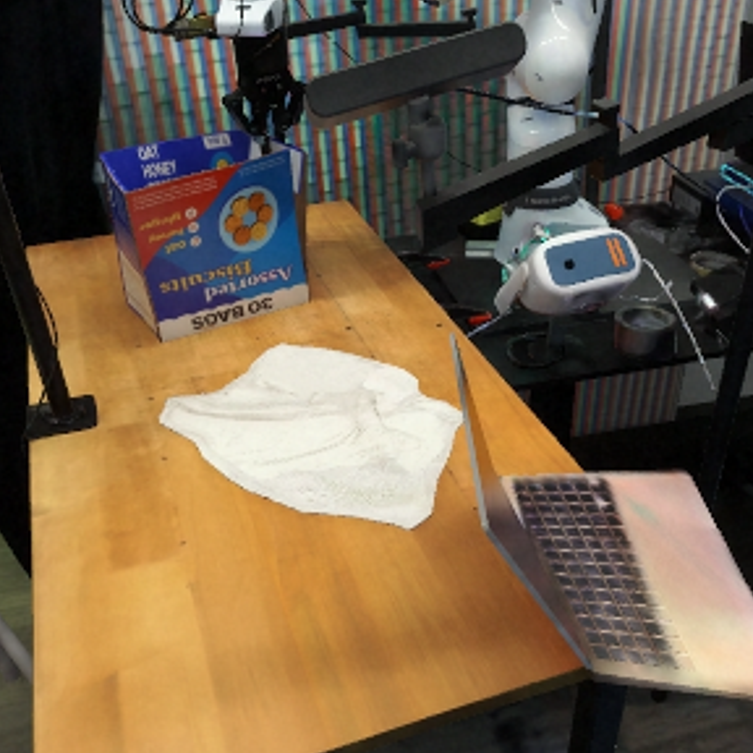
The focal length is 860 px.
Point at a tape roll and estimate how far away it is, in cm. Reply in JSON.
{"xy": [649, 338], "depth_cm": 132.8}
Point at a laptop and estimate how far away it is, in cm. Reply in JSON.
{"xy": [576, 534], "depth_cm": 87.7}
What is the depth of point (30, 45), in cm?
147.0
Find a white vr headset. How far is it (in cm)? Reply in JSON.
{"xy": [594, 275], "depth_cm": 120.1}
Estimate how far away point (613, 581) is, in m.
0.82
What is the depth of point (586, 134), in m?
0.79
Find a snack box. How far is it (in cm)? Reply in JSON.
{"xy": [234, 257], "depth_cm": 124.3}
